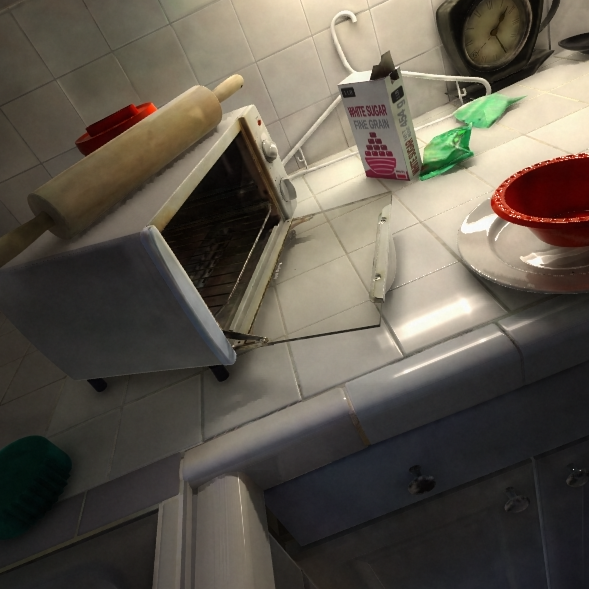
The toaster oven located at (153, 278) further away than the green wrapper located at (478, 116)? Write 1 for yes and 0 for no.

0

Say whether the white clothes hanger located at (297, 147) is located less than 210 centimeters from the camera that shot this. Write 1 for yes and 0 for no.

1

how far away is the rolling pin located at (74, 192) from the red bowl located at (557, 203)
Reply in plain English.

The distance is about 50.9 centimeters.

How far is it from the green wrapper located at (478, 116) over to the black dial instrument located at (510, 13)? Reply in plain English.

It's about 19.2 centimeters.

